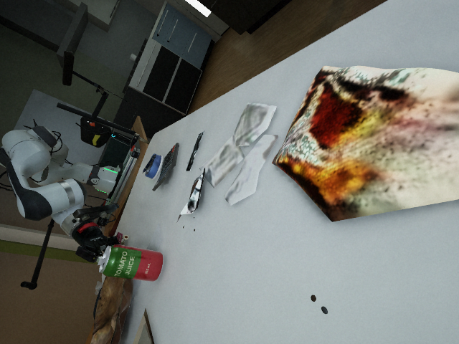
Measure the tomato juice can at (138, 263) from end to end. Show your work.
Actual size ≈ 12.6 cm
Edge pixels: (101, 259), (162, 266)
Size in pixels = √((162 - 101)² + (266 - 259)²) = 61 px
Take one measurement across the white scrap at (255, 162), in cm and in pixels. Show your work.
Actual size ≈ 11.9 cm
Edge pixels: (234, 203), (271, 134)
Size in pixels = √((271 - 234)² + (203 - 134)²) = 78 px
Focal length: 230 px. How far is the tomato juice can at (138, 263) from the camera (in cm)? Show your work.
Distance from the camera = focal length × actual size / size in pixels = 230 × 12.6 / 61 = 47.5 cm
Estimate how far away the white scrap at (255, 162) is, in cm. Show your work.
Distance from the camera = focal length × actual size / size in pixels = 230 × 11.9 / 78 = 35.1 cm
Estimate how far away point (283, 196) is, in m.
0.29
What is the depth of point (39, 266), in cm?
142.2
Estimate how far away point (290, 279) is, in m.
0.24
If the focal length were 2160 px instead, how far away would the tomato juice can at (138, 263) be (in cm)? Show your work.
Distance from the camera = focal length × actual size / size in pixels = 2160 × 12.6 / 61 = 446.2 cm
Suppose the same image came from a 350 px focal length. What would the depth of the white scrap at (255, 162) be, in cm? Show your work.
Distance from the camera = focal length × actual size / size in pixels = 350 × 11.9 / 78 = 53.4 cm
